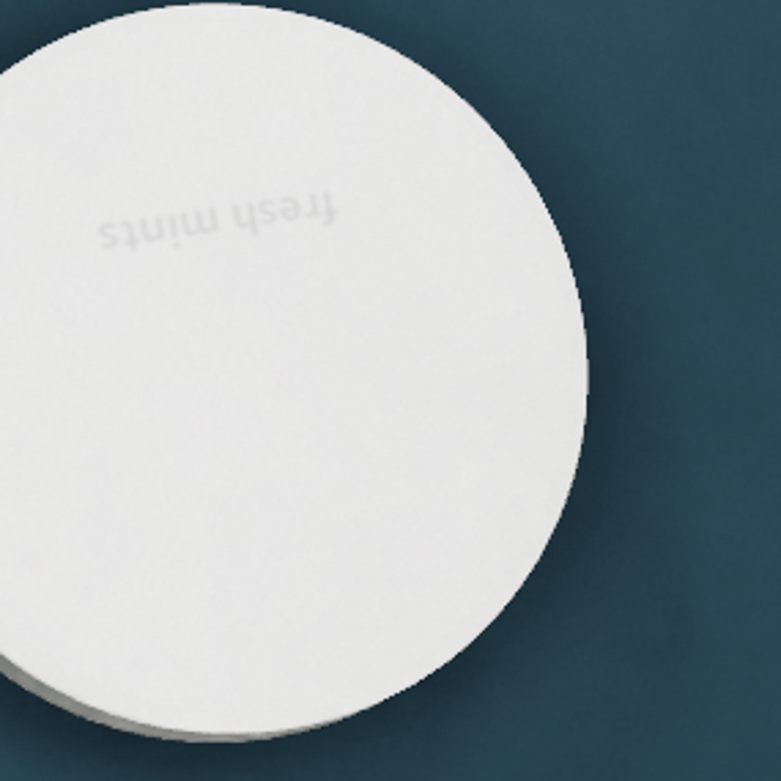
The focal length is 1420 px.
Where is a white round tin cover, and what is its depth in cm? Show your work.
Location: (316, 332)
Edge pixels: (221, 5), (221, 733)
Apparent span = 733 - 5 = 728 px
Physical span ≈ 7.4 cm
Distance from the camera = focal length × physical span / apparent span = 1420 × 7.4 / 728 = 14.4 cm
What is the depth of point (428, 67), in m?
0.180
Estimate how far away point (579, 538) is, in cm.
17.3
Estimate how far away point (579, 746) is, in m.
0.168
